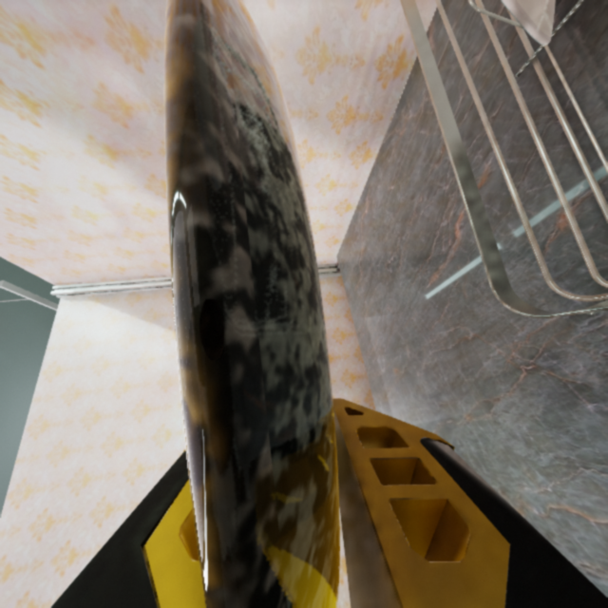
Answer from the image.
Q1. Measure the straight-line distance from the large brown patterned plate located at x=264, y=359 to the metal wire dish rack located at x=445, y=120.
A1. 24.7 centimetres

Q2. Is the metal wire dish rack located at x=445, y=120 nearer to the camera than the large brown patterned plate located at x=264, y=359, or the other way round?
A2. the large brown patterned plate

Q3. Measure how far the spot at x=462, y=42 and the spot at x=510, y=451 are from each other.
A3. 49.4 centimetres

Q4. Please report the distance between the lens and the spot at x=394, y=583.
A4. 2.9 centimetres

